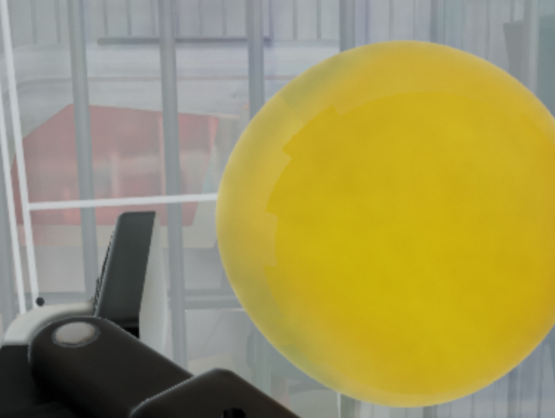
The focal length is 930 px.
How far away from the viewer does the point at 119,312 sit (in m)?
0.123

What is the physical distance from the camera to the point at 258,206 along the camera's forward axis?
155mm

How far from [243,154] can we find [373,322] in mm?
37

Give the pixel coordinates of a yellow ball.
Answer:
(407, 212)

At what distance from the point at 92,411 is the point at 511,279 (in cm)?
7.6

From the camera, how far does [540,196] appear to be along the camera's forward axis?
15.1 cm

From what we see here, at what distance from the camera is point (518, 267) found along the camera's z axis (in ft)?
0.492

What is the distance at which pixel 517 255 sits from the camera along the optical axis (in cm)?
14.9

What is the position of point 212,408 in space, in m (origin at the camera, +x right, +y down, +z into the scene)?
(-0.007, 0.020, 0.092)

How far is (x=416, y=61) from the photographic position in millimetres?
157

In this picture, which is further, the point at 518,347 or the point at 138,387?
the point at 518,347

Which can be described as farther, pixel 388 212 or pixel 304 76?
pixel 304 76

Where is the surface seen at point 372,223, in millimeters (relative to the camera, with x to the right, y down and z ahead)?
(15, 2, 145)

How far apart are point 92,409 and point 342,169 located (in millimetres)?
62

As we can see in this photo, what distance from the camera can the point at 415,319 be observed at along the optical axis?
14.9cm

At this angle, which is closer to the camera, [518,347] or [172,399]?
[172,399]

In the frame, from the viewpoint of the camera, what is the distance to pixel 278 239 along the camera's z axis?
0.500ft

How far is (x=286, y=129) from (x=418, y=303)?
1.41 inches
